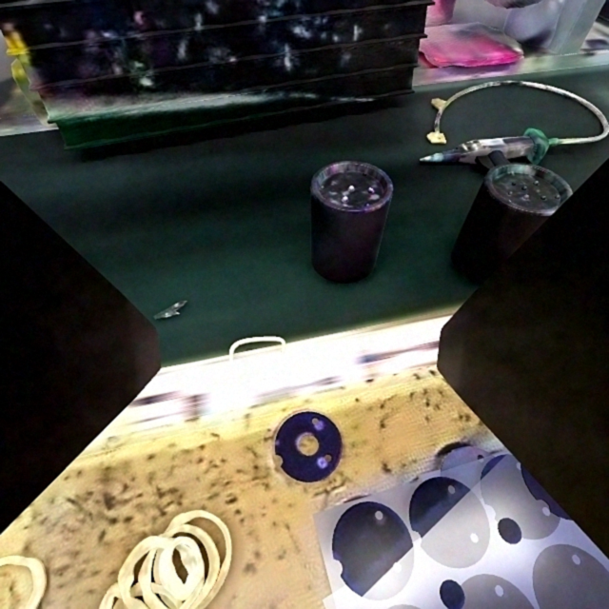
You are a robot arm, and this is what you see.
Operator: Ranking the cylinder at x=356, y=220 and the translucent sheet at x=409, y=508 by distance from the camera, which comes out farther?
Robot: The cylinder
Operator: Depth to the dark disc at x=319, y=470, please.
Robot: Around 24.2 cm
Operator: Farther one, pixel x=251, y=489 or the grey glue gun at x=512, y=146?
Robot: The grey glue gun at x=512, y=146
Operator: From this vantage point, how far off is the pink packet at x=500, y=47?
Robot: Around 63.0 cm
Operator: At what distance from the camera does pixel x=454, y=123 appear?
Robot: Around 56.1 cm
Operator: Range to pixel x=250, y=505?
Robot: Around 23.2 cm
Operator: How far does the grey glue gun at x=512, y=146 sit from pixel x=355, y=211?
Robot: Around 33.4 cm
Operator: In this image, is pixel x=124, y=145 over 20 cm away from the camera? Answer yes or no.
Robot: Yes
